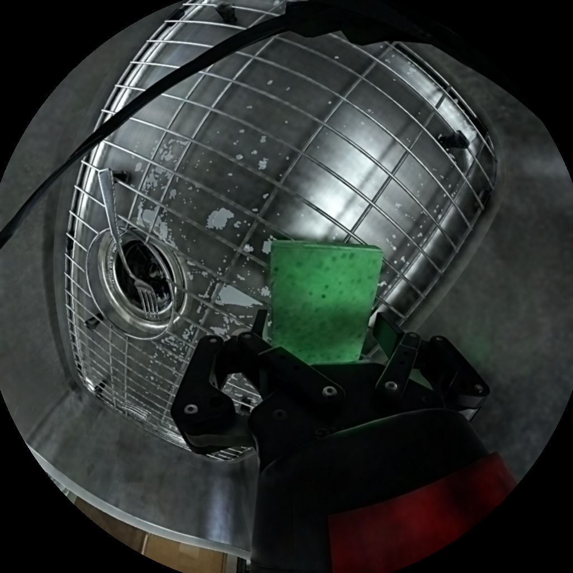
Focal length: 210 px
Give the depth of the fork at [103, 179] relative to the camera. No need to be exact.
4 inches.
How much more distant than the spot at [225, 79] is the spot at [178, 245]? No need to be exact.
3 inches.
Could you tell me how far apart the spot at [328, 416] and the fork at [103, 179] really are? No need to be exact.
8 inches.
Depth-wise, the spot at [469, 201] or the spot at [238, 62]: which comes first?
The spot at [238, 62].
